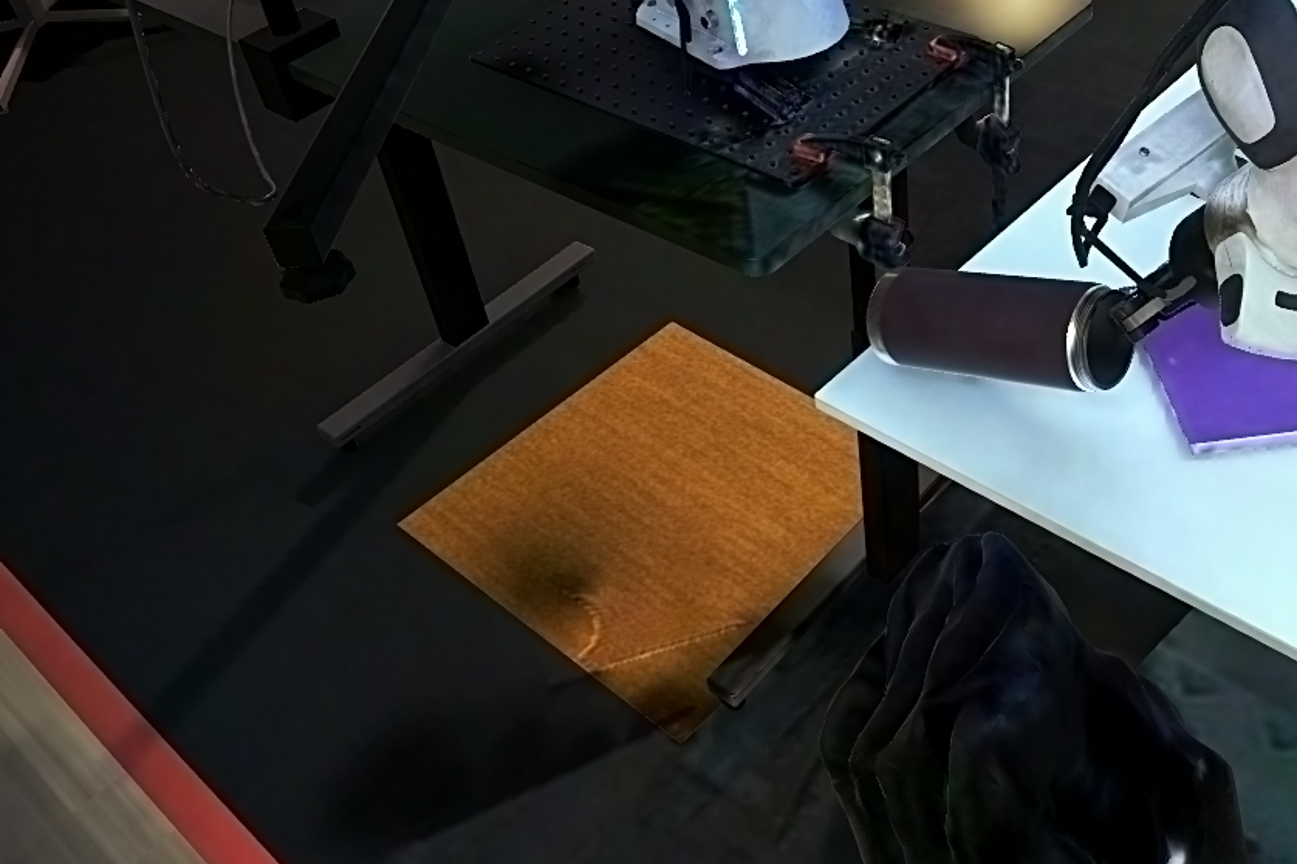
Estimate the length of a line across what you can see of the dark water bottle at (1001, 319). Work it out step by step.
Real size ≈ 8.5 cm
Edge pixels: (997, 380), (1005, 274)
Size in the image = √((1005 - 997)² + (380 - 274)²) = 106 px
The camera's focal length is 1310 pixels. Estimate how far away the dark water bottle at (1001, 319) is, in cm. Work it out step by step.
Distance = focal length · real size / size in the image = 1310 · 8.5 / 106 = 105.0 cm
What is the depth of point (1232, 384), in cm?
108.8
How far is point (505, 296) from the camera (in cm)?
233.3
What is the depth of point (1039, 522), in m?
1.026
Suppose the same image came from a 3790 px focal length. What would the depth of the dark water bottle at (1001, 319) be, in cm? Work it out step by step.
Distance = focal length · real size / size in the image = 3790 · 8.5 / 106 = 303.9 cm
